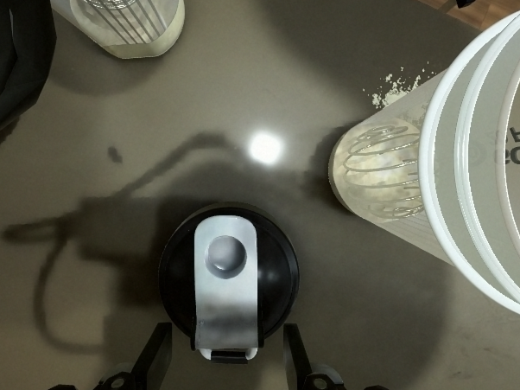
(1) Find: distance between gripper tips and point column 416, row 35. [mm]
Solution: 238 mm.
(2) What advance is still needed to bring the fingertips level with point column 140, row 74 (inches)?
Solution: 1.7 in.
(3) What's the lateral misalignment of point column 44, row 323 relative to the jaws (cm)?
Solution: 13.6 cm left.
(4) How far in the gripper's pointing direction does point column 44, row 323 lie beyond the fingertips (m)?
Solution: 0.041 m.
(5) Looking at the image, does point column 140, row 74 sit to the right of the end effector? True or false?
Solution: False.
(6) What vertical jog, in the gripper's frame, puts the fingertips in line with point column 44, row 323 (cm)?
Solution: 1.9 cm down.
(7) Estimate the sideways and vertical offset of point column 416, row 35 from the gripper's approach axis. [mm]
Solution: 135 mm right, then 191 mm up.
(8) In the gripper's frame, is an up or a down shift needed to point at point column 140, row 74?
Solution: Up.
